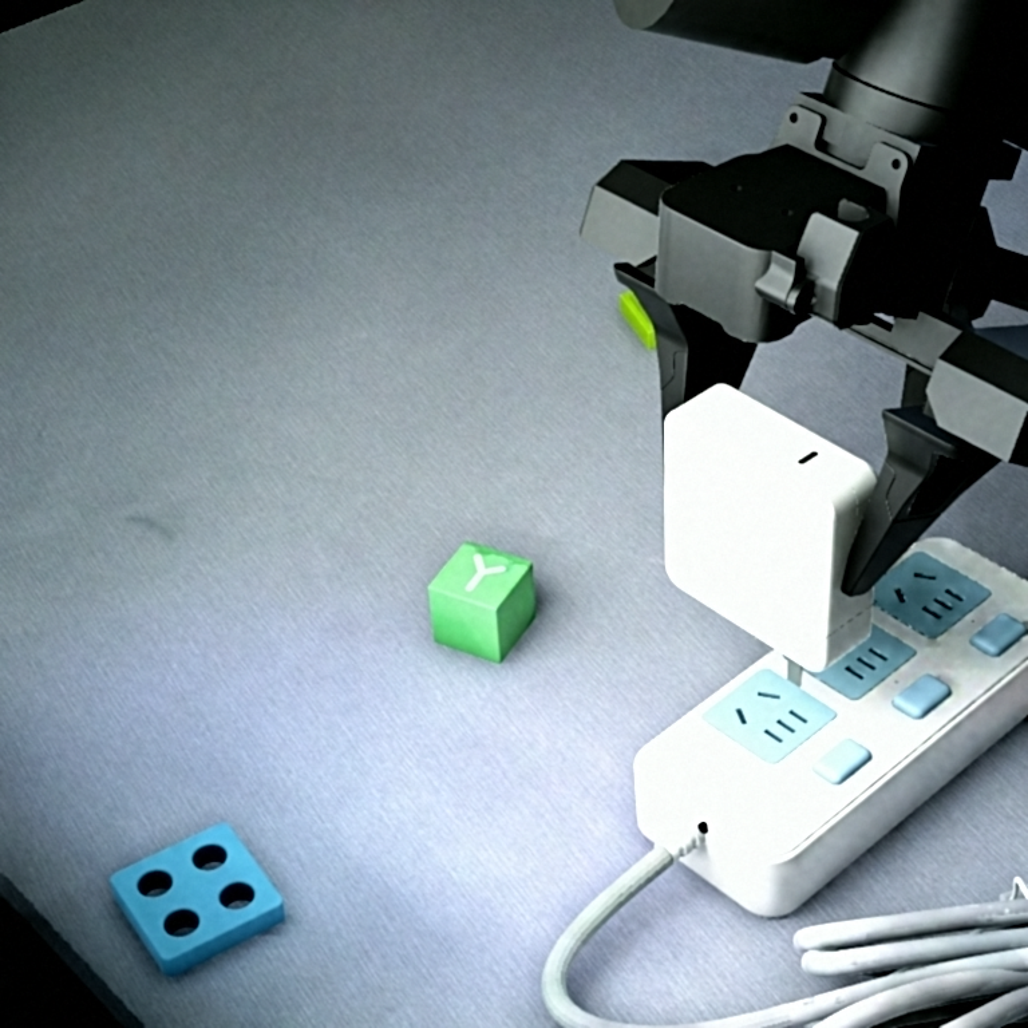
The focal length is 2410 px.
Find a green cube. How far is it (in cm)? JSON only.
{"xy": [482, 594], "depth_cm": 88.8}
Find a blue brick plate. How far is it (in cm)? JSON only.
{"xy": [241, 881], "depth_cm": 81.5}
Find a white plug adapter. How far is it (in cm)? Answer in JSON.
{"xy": [768, 526], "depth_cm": 77.3}
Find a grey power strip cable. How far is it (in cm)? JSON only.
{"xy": [645, 874], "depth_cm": 78.9}
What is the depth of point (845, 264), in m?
0.675
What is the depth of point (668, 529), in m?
0.817
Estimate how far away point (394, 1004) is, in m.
0.783
